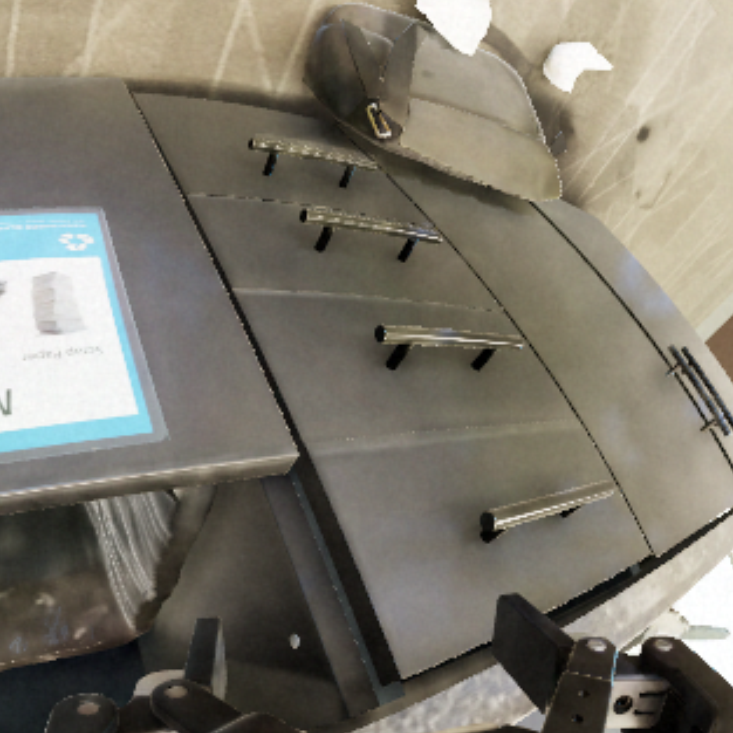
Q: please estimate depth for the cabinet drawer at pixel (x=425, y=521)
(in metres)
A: 0.301 m.
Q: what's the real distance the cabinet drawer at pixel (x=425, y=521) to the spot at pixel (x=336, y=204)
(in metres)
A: 0.368 m.
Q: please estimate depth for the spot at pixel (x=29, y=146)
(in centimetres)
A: 41.5 cm.
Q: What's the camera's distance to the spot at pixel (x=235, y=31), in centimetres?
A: 68.8 cm.
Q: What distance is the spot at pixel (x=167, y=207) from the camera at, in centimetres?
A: 41.3 cm.
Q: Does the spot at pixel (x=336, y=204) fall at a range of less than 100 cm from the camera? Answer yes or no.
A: Yes.
